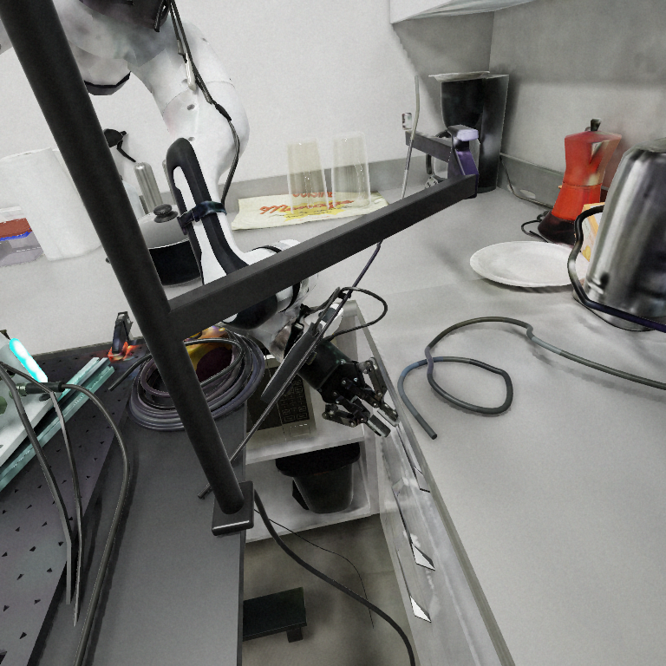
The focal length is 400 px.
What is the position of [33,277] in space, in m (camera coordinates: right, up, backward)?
(-0.831, 0.155, -1.112)

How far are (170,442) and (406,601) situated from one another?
2.766 feet

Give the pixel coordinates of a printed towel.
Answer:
[265, 212]

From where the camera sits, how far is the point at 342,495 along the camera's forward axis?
49.44 inches

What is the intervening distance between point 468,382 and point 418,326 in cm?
16.5

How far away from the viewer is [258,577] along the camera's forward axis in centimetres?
127.1

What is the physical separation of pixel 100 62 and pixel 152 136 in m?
0.888

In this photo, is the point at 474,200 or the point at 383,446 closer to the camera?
the point at 383,446

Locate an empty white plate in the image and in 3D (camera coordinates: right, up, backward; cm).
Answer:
[535,268], at (43.2, 13.8, -85.6)

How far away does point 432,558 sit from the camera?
25.17 inches

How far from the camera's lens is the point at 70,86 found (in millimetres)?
197

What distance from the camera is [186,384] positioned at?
0.992 feet

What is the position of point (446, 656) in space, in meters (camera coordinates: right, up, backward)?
(0.188, -0.536, -0.666)

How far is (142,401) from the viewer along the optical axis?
0.537 metres

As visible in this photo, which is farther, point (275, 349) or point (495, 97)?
point (495, 97)

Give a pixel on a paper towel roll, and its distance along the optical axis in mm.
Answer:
(49, 185), 1109 mm

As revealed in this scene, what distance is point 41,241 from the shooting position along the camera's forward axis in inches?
46.17

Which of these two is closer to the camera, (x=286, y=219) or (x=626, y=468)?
(x=626, y=468)

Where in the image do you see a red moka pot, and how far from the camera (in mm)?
(579, 163), 880 mm

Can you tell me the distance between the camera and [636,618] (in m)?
0.333

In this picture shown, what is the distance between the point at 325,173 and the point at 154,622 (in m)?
1.361
